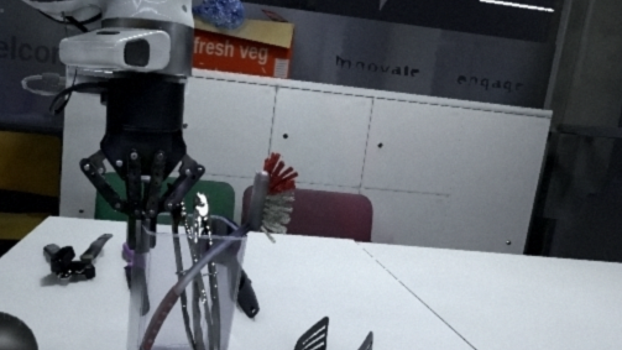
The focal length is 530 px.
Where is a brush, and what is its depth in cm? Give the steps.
Position in the image: (261, 188)
Opposite edges: (252, 194), (291, 211)
Span in pixels = √((291 - 252)² + (211 - 194)²) = 43 px
Physical span ≈ 4.5 cm
Depth = focal length · physical span / span in pixels = 530 · 4.5 / 43 = 55.5 cm
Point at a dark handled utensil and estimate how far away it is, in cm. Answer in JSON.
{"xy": [83, 267], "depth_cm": 86.9}
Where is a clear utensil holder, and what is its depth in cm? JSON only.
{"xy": [191, 337], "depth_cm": 53.8}
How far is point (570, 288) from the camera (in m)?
1.130
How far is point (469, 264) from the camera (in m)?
1.240
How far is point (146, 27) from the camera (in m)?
0.469
